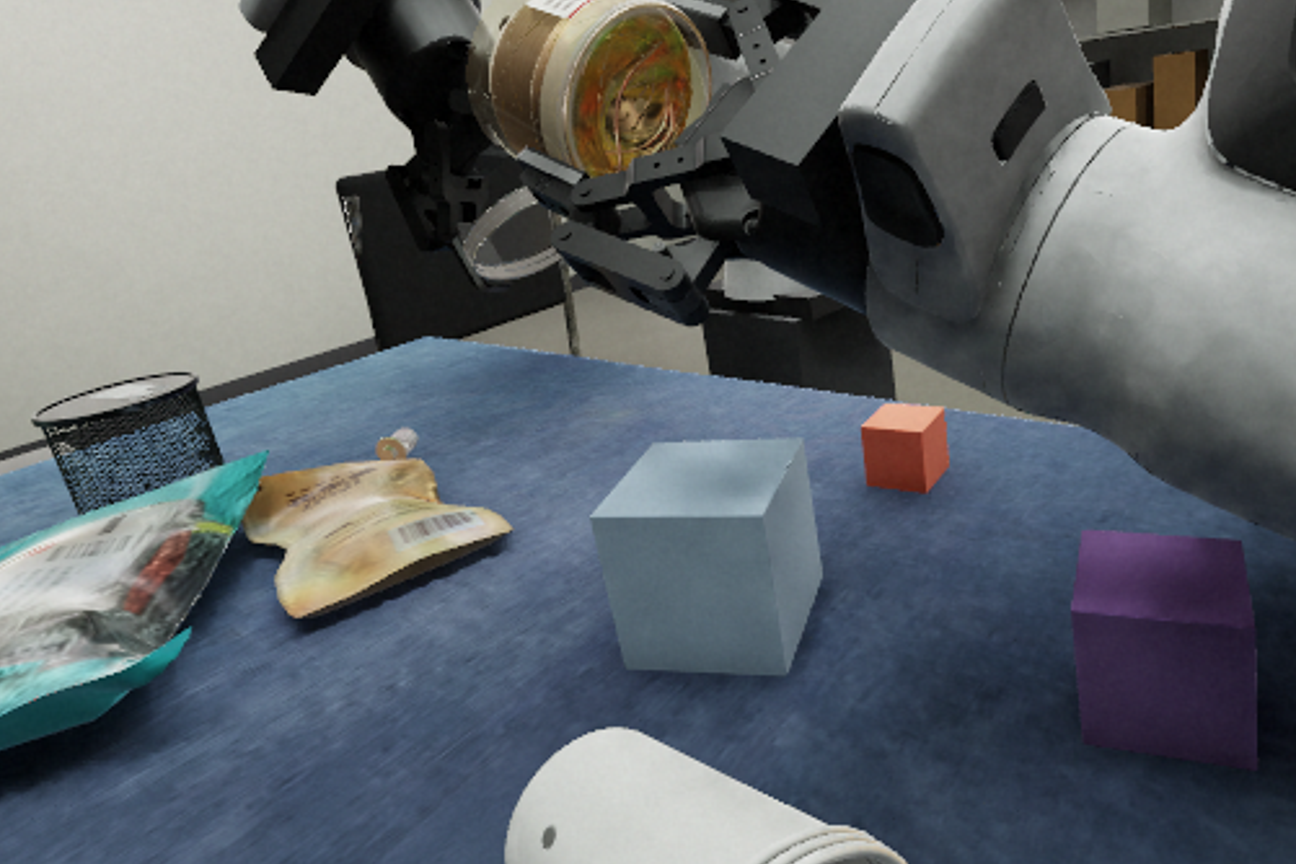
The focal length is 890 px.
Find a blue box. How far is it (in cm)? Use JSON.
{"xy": [699, 529], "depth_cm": 32.6}
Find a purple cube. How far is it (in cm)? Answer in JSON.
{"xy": [1136, 637], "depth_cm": 26.5}
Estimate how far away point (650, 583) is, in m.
0.339
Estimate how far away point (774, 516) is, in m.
0.333
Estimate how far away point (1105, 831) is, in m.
0.252
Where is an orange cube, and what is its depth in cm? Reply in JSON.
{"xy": [898, 435], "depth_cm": 46.3}
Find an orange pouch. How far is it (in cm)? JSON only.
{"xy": [410, 529], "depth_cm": 46.8}
